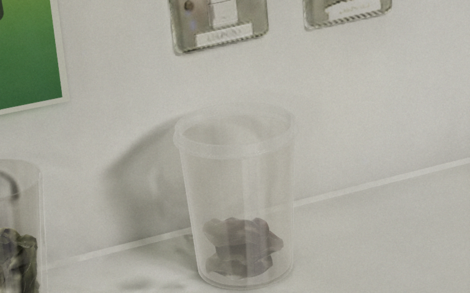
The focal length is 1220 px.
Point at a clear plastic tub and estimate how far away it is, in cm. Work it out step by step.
Pixel: (222, 147)
Edge pixels: (236, 102), (236, 289)
Span in the image = 289 - 102 = 187 px
Actual span ≈ 15.5 cm
Distance from the camera = focal length × actual span / span in the image = 1220 × 15.5 / 187 = 101.1 cm
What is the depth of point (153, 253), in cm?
105.8
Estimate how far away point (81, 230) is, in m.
1.049
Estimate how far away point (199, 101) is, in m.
1.056
